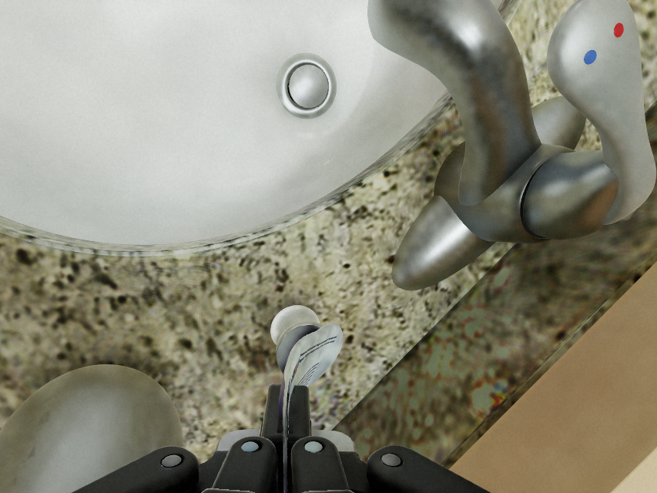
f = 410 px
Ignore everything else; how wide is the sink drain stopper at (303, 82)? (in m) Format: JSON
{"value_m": 0.036}

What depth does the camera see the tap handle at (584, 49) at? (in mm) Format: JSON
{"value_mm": 115}

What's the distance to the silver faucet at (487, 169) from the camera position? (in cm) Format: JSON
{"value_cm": 20.0}

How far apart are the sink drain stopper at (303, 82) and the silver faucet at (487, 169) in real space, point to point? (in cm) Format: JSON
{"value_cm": 21.3}

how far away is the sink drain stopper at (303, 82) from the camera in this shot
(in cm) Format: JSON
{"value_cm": 36.1}

